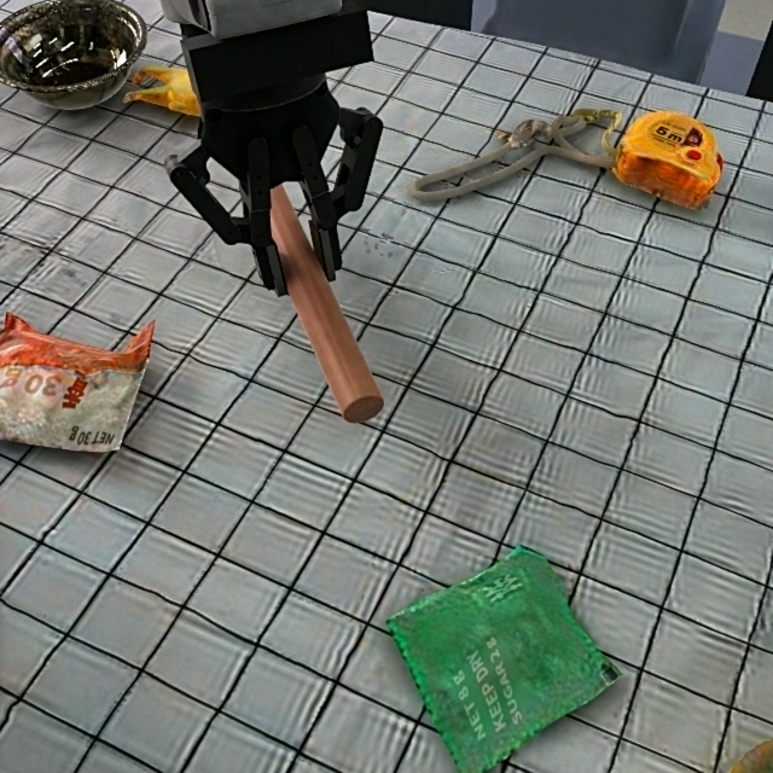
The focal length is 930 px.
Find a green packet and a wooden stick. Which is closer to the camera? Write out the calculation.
Green packet: at (515, 660), depth ≈ 47.7 cm
Wooden stick: at (347, 388), depth ≈ 53.5 cm
Compare the depths: 47.7 < 53.5
Closer to the camera: green packet
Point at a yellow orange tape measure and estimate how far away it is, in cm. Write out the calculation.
Location: (687, 157)
Opposite edges: (624, 136), (719, 175)
Size in pixels = √((719 - 624)² + (175 - 136)²) = 103 px
True size ≈ 7.4 cm
Depth = focal length · true size / size in pixels = 930 · 7.4 / 103 = 66.8 cm
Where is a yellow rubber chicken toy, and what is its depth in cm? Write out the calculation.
Location: (174, 98)
Opposite edges: (161, 104), (168, 67)
Size in pixels = √((168 - 161)² + (104 - 67)²) = 38 px
True size ≈ 3.1 cm
Depth = focal length · true size / size in pixels = 930 · 3.1 / 38 = 75.9 cm
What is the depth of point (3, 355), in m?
0.581
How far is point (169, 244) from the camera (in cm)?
68.0
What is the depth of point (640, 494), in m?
0.555
